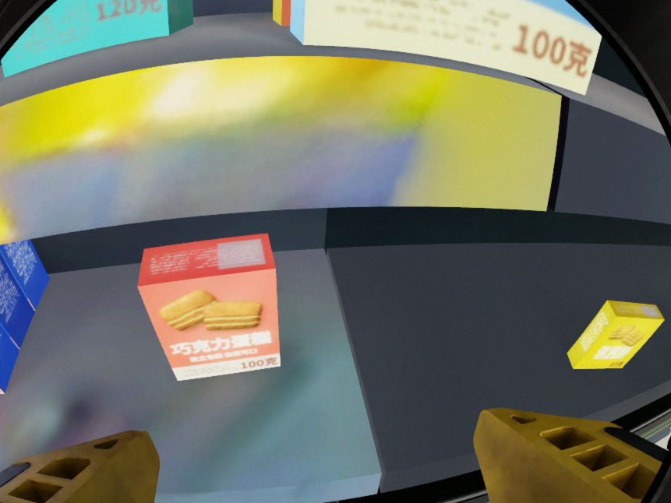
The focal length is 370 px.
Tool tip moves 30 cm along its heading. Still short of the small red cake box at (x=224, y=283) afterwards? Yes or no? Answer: no
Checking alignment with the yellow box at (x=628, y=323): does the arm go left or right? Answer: right
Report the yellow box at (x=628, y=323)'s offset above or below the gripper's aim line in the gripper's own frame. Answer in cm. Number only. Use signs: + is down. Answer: 5.7
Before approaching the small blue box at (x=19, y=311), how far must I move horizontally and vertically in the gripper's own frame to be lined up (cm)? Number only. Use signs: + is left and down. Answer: (29.9, 6.3)
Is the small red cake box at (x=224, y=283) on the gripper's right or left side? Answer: left
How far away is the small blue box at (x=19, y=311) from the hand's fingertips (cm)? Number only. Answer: 37.0
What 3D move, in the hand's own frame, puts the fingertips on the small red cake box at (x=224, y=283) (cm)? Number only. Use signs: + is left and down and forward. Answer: (5.2, 1.3, 14.3)
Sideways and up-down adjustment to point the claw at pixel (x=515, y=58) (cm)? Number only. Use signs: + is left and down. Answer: (-5.3, -10.1)
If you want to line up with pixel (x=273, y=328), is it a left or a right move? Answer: left
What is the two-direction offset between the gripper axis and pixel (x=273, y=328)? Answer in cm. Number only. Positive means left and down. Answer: (2.5, 6.0)
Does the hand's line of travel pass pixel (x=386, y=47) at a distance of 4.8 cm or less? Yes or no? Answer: no
